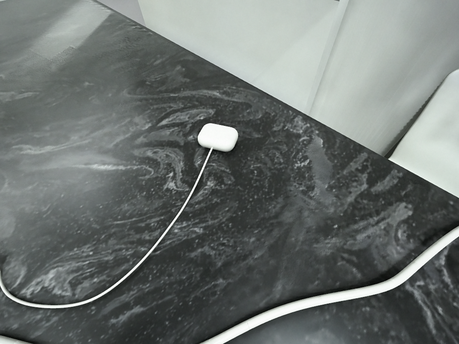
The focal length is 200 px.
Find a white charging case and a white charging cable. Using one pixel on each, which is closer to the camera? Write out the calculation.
White charging case: at (226, 140), depth ≈ 29.9 cm
White charging cable: at (61, 306), depth ≈ 19.9 cm
Comparison: 19.9 < 29.9
Closer: white charging cable
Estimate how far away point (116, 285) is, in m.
0.209
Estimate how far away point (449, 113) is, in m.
0.520
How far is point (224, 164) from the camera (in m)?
0.300
